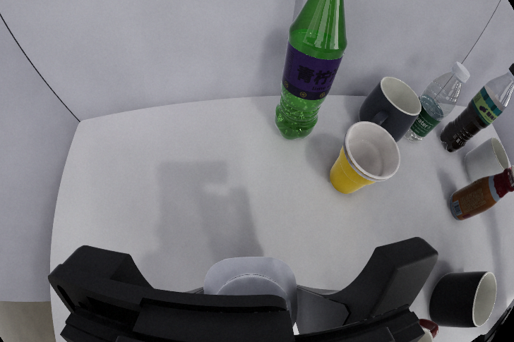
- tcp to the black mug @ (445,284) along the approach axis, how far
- 0.7cm
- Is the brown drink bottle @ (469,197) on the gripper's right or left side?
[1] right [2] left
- [1]
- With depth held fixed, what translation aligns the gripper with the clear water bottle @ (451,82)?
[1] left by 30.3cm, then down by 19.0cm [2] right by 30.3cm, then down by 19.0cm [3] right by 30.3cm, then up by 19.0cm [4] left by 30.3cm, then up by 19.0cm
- [3]
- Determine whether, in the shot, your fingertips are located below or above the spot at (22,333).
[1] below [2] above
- [2]
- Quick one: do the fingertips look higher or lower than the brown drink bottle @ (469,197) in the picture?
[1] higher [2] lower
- [2]
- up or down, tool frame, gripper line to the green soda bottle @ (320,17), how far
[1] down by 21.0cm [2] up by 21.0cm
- [2]
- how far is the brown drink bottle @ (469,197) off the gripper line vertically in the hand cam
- up by 1.4cm
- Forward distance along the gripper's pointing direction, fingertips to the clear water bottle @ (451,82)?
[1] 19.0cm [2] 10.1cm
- [2]
